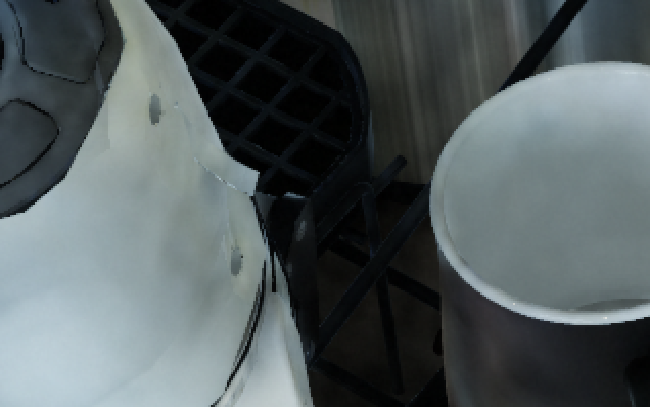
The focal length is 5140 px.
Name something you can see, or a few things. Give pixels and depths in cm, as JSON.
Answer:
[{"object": "drip tray grid", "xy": [285, 160], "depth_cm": 138.2}]

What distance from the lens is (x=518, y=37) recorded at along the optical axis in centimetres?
143.0

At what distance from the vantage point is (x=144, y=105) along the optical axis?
36.39 inches

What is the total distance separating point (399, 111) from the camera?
1455 mm

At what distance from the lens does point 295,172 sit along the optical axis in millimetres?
1379

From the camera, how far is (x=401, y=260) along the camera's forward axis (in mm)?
1493

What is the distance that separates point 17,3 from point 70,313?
61mm

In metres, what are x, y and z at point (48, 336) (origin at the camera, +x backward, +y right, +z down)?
(-0.943, -0.051, 0.024)

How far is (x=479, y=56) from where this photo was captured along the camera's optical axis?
1.433 m

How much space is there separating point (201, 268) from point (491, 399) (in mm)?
286

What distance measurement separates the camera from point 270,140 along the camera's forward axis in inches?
55.28

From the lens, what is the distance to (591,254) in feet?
4.319

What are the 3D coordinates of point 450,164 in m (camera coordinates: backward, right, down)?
(-1.246, 0.030, -0.009)

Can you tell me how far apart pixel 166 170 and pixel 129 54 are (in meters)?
0.026
